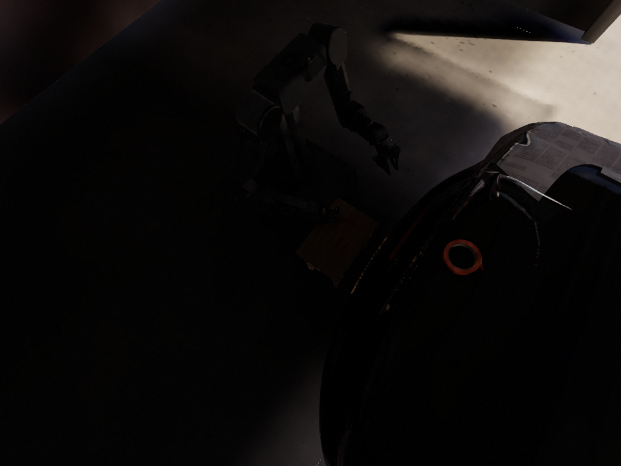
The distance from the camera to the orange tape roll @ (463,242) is 0.69 m.
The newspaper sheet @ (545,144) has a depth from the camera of 0.77 m.
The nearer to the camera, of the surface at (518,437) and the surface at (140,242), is the surface at (518,437).
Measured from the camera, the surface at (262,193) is 1.13 m away.
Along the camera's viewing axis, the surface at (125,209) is 2.17 m out.
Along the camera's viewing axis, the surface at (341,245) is 1.37 m out.
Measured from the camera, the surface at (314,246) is 1.38 m away.
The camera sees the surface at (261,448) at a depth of 1.56 m.
